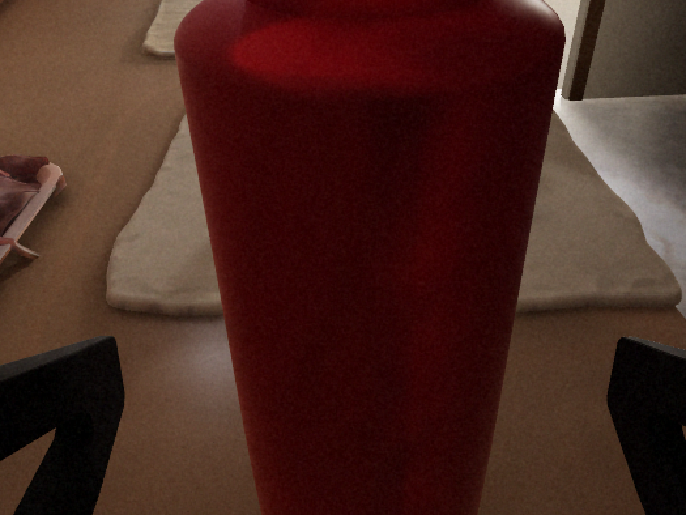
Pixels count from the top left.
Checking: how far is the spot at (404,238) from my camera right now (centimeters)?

Around 8.7 cm

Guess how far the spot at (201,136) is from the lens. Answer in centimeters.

Around 9.2 cm

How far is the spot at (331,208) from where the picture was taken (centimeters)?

Around 8.4 cm

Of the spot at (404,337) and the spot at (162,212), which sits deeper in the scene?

The spot at (162,212)

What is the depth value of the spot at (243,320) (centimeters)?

Around 10.8 cm

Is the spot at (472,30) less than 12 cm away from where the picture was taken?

Yes

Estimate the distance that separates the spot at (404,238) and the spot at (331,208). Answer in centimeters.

Around 1.1 cm

